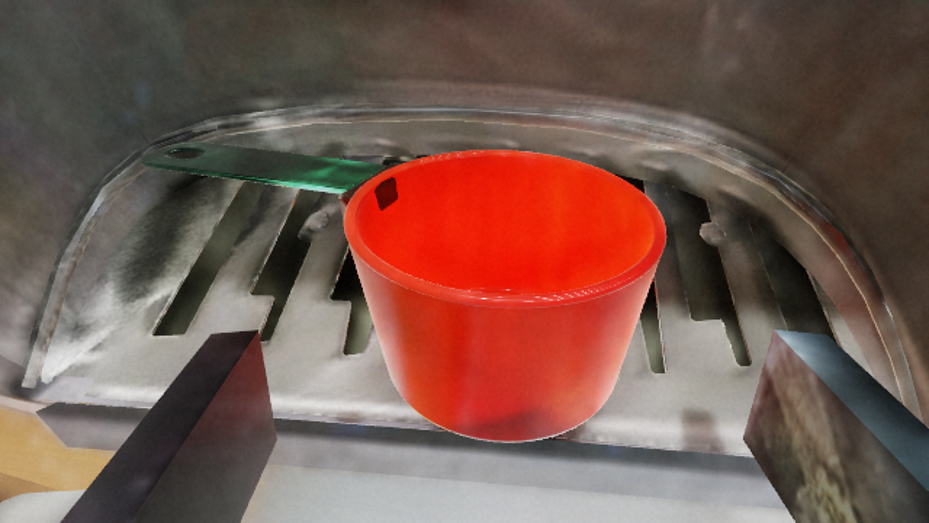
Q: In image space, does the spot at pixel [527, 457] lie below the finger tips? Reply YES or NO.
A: YES.
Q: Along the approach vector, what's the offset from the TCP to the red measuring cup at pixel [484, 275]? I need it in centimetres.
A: Still 5 centimetres.
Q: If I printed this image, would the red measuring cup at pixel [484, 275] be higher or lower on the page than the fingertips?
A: The red measuring cup at pixel [484, 275] is higher in the image.
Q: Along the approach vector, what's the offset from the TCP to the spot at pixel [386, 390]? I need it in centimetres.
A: Still 3 centimetres.
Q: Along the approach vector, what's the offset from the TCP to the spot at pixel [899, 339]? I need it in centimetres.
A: Still 3 centimetres.
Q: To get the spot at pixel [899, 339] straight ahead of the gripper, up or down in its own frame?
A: Shift down.
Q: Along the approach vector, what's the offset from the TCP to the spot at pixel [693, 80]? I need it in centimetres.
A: Still 7 centimetres.
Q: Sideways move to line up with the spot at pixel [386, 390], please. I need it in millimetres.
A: Approximately 26 millimetres left.
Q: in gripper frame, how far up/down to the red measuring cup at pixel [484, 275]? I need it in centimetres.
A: Go 1 centimetre down.
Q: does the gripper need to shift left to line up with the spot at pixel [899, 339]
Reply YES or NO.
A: NO
